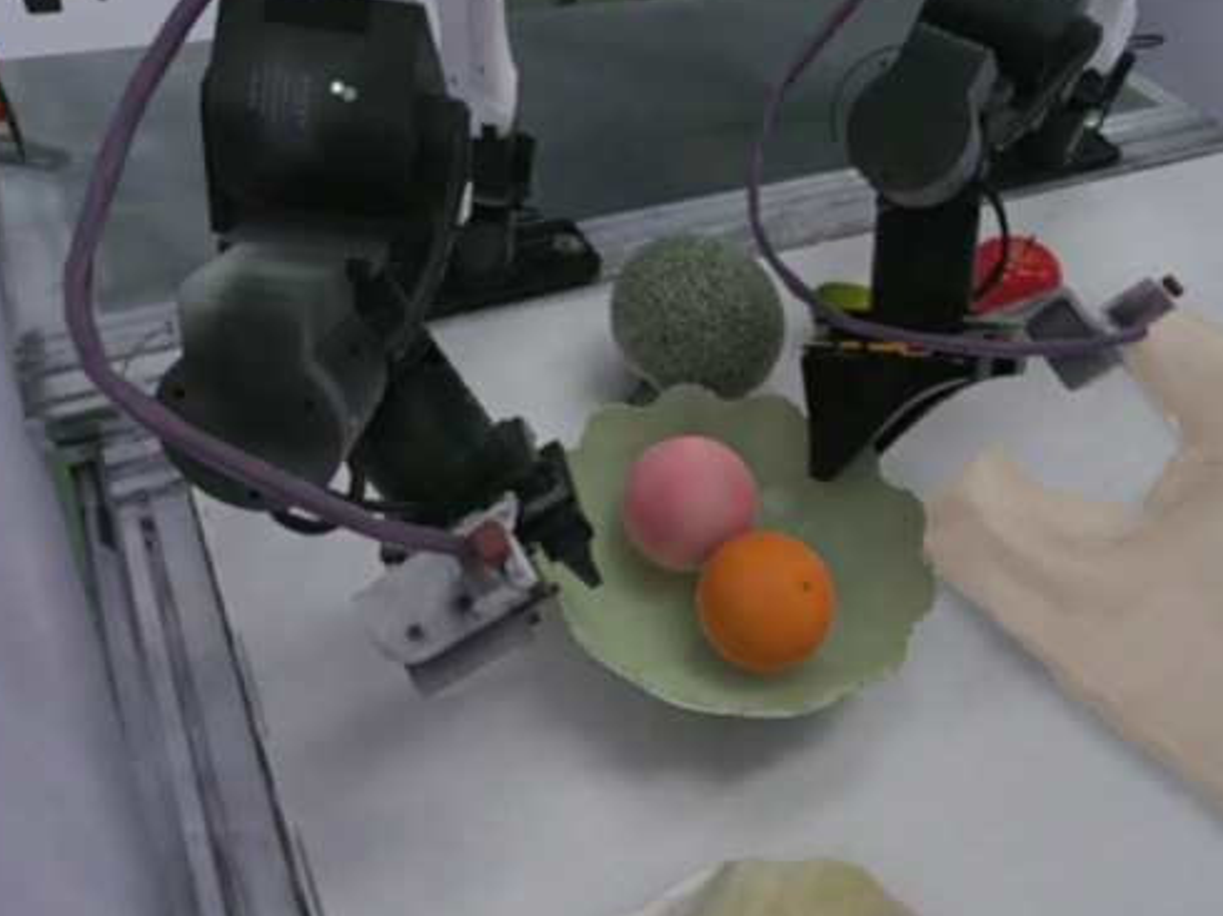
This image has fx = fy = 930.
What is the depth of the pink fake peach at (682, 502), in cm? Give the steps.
Real span ≈ 7.8 cm
Edges: (634, 543), (738, 456)
Span in pixels = sqrt((738 - 634)^2 + (543 - 456)^2) = 136 px
Distance from the camera = focal length * real span / span in pixels = 930 * 7.8 / 136 = 53.3 cm
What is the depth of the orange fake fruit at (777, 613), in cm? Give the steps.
Real span ≈ 7.5 cm
Edges: (716, 551), (815, 651)
Span in pixels = sqrt((815 - 716)^2 + (651 - 551)^2) = 141 px
Distance from the camera = focal length * real span / span in pixels = 930 * 7.5 / 141 = 49.5 cm
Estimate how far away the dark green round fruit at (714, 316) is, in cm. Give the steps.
Real span ≈ 11.4 cm
Edges: (609, 321), (783, 313)
Span in pixels = sqrt((783 - 609)^2 + (321 - 313)^2) = 174 px
Distance from the camera = focal length * real span / span in pixels = 930 * 11.4 / 174 = 60.9 cm
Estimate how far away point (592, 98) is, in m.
0.94
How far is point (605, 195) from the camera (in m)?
0.83
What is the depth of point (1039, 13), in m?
0.46
